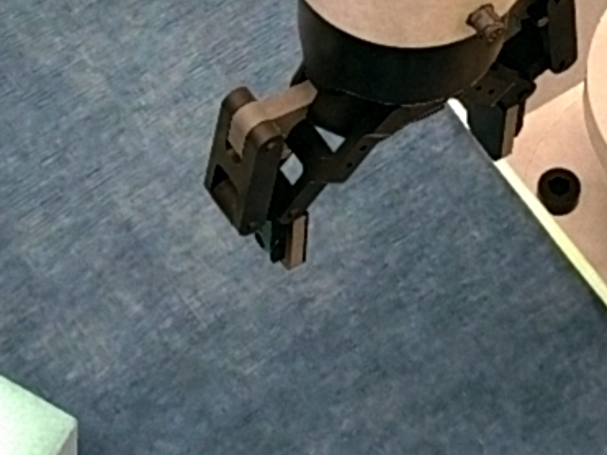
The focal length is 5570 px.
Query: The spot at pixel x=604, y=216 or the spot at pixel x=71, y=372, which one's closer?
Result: the spot at pixel x=71, y=372
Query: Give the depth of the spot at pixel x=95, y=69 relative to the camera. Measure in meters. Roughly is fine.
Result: about 2.4 m
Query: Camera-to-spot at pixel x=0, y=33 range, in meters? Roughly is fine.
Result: about 2.5 m
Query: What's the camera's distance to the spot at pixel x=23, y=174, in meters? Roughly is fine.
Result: about 2.4 m
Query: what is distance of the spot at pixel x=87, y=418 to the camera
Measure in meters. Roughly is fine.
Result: about 2.4 m
